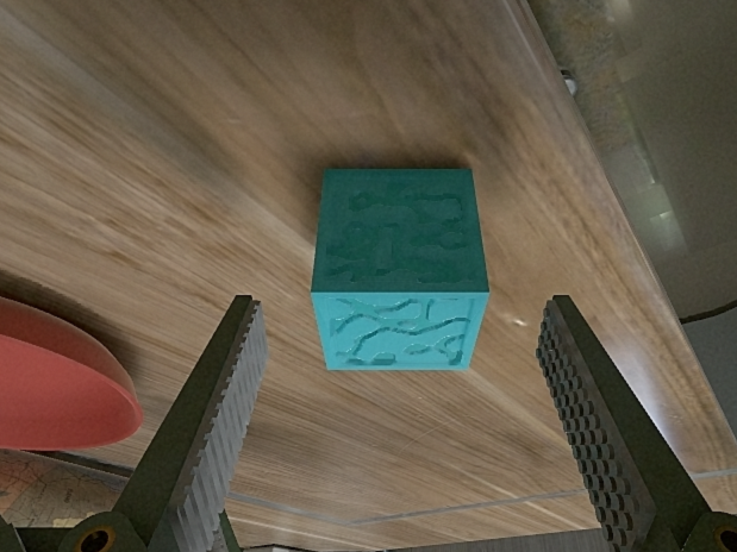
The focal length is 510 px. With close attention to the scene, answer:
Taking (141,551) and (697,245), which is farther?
(697,245)

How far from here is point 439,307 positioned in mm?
150

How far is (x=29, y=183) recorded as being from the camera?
0.183m

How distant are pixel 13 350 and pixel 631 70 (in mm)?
1202

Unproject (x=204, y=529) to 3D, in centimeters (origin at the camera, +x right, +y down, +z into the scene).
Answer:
(-3.4, 5.2, 10.8)

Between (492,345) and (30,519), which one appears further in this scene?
(30,519)

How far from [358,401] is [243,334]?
0.708 ft

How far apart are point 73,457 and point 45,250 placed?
31.6cm

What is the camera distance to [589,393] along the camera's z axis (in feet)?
0.388

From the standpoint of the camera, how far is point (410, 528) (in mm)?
715

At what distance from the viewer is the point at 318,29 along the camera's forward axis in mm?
132

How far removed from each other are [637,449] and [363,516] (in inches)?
24.10

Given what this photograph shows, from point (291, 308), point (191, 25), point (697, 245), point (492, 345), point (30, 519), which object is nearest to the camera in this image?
point (191, 25)

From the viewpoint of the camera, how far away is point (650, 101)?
1.133 metres

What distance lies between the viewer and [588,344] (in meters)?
0.130

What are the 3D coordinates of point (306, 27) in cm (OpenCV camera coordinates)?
(-1.6, -6.5, 13.2)

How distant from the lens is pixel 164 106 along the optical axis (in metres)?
0.154
